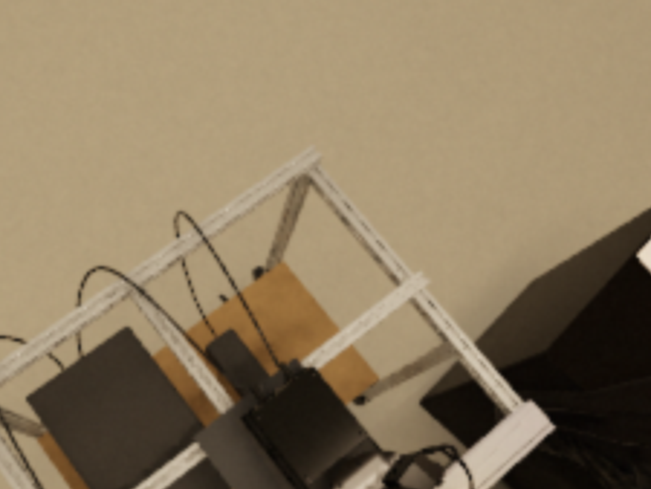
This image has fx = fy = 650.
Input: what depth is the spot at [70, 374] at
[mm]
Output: About 767mm.
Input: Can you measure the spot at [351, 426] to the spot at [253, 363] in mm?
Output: About 441mm.
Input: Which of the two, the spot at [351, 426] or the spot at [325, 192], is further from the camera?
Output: The spot at [325, 192].
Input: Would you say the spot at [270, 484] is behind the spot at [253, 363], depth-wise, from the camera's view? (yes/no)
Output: No.
